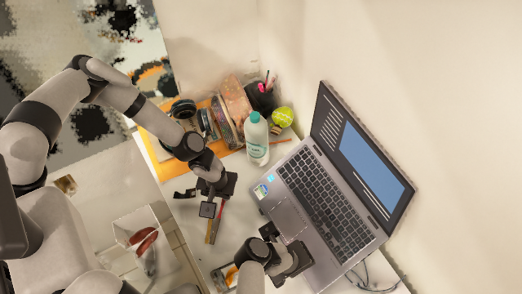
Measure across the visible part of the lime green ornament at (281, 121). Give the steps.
Real span ≈ 8.6 cm
Edge pixels: (279, 133), (284, 106)
Span in the image = √((284 - 279)² + (133 - 106)²) = 27 px
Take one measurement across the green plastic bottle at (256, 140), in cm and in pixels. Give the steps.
Real span ≈ 6.4 cm
Edge pixels: (245, 141), (268, 140)
Span in the image = √((268 - 245)² + (141 - 140)²) = 23 px
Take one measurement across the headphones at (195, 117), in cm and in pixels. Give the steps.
Real span ≈ 14.2 cm
Edge pixels: (175, 102), (212, 130)
Span in the image = √((212 - 175)² + (130 - 102)²) = 46 px
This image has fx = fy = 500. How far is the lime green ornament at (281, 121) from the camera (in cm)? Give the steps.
Distance from the camera = focal length · real span / span in the image = 500 · 8.6 / 27 = 159.3 cm
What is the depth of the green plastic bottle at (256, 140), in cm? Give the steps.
Distance from the camera = focal length · real span / span in the image = 500 · 6.4 / 23 = 139.1 cm
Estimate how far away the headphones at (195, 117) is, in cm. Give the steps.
Distance from the camera = focal length · real span / span in the image = 500 · 14.2 / 46 = 154.3 cm
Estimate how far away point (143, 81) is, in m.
1.44
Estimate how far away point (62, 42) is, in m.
1.21
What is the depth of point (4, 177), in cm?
71.6
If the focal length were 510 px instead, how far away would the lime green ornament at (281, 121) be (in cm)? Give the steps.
Distance from the camera = focal length · real span / span in the image = 510 · 8.6 / 27 = 162.4 cm
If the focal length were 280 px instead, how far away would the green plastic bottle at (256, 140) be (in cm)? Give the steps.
Distance from the camera = focal length · real span / span in the image = 280 · 6.4 / 23 = 77.9 cm
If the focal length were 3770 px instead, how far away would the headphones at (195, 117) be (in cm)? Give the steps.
Distance from the camera = focal length · real span / span in the image = 3770 · 14.2 / 46 = 1163.8 cm
